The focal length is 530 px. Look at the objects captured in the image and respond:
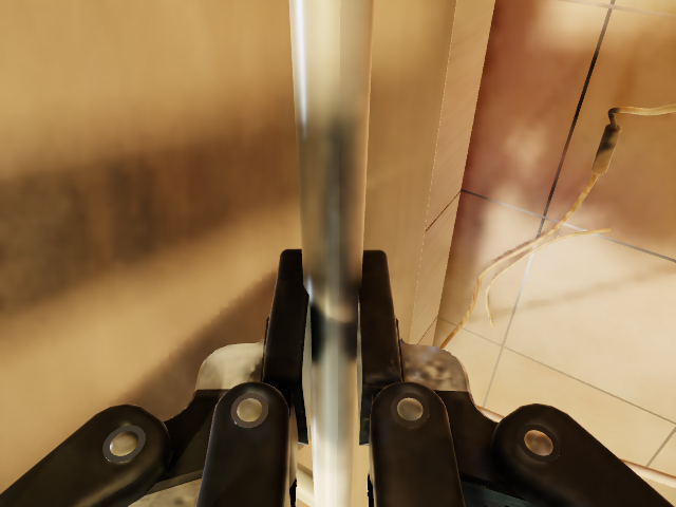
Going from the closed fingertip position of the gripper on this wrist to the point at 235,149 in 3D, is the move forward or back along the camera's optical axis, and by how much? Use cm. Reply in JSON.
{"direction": "back", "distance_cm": 2.1}

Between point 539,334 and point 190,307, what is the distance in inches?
43.66

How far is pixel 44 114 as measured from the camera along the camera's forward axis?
7.0 cm

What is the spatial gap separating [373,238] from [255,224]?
70 millimetres

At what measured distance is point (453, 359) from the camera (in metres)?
0.097

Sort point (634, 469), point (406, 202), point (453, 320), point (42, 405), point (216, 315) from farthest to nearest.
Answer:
point (453, 320) > point (634, 469) > point (406, 202) > point (216, 315) > point (42, 405)

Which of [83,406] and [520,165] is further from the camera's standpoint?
[520,165]

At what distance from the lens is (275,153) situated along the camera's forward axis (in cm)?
11.7

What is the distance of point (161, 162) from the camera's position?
0.090 meters

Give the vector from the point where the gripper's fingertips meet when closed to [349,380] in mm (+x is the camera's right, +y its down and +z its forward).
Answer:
(4, 23, -3)

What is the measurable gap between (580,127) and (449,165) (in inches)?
9.32

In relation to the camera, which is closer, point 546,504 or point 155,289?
point 546,504

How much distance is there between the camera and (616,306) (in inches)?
38.36

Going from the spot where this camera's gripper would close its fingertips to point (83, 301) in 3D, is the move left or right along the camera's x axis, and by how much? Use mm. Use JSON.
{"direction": "left", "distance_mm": 40}

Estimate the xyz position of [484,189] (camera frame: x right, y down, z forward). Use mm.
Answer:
(275, -120, 995)

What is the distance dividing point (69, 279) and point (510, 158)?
0.932 meters

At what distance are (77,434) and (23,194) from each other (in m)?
0.036

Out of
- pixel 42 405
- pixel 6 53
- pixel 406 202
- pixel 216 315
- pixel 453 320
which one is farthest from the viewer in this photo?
pixel 453 320

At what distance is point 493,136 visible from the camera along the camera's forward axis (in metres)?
0.927

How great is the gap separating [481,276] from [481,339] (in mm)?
251

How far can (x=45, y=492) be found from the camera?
0.073 m

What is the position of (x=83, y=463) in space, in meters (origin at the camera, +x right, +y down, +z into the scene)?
(-0.037, 0.030, 0.076)

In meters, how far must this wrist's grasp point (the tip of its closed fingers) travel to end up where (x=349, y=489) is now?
0.072

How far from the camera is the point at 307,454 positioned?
20.7 centimetres

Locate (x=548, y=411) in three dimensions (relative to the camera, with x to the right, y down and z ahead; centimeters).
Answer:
(3.3, 2.5, 8.2)

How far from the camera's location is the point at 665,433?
1.068 metres

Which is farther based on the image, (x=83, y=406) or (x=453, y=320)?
(x=453, y=320)
